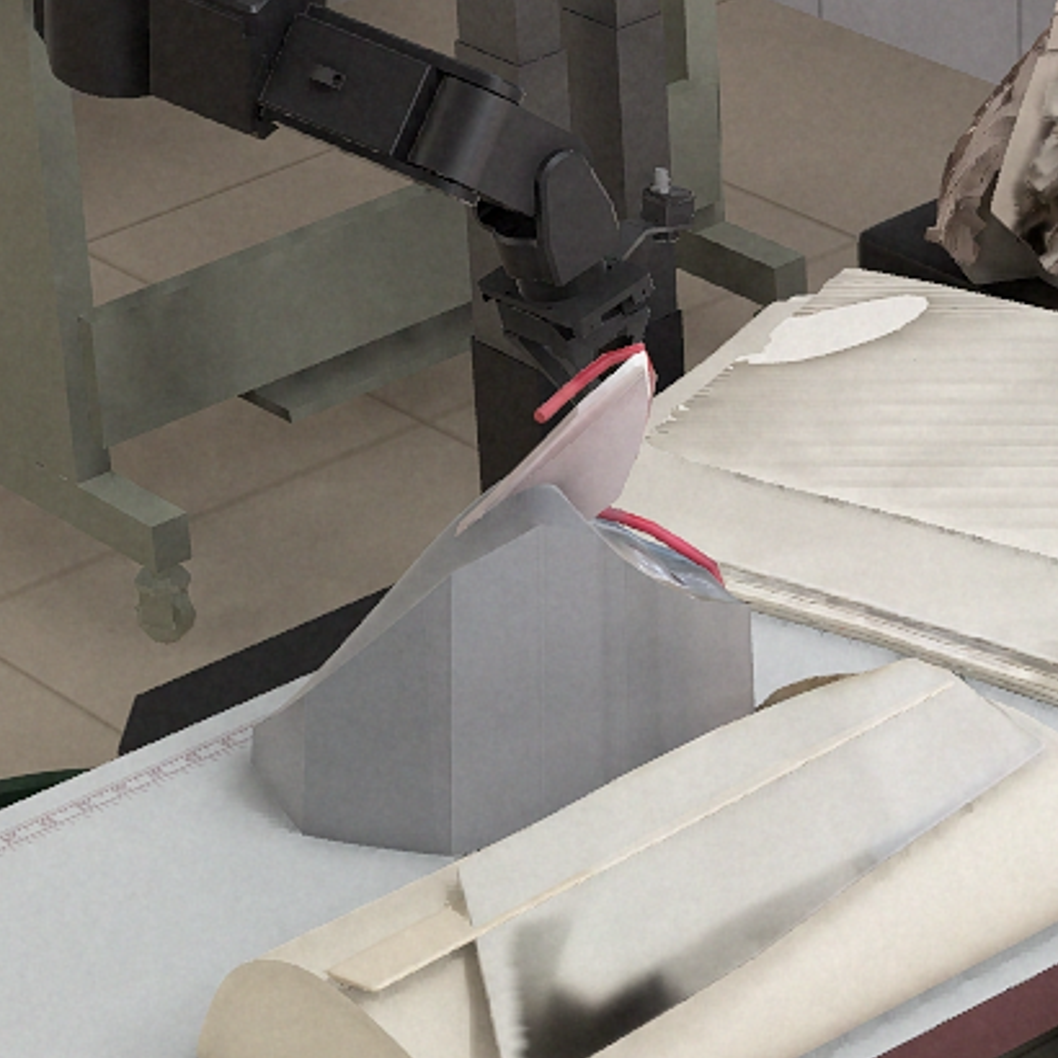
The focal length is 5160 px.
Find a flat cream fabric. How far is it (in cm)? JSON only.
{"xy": [677, 499], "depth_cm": 329.0}
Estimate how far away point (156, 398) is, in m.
4.79
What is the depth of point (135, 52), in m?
3.24
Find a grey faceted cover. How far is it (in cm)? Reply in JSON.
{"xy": [463, 648], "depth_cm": 294.2}
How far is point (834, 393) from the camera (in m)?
3.39
